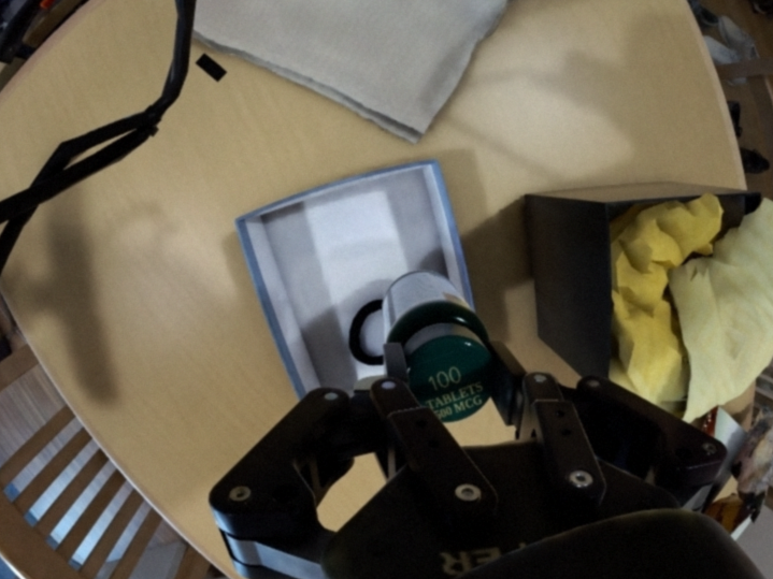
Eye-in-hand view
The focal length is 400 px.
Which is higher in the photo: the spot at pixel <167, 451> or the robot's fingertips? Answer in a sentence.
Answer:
In the photo, the robot's fingertips appear higher than the spot at pixel <167, 451>.
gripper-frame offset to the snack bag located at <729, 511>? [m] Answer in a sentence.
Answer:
Using the gripper's own axes, the move from the fingertips to the snack bag located at <729, 511> is 0.370m right, 0.227m down and 0.036m forward.
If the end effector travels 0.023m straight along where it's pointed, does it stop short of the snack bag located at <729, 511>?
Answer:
yep
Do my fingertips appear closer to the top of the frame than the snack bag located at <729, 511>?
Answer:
Yep.
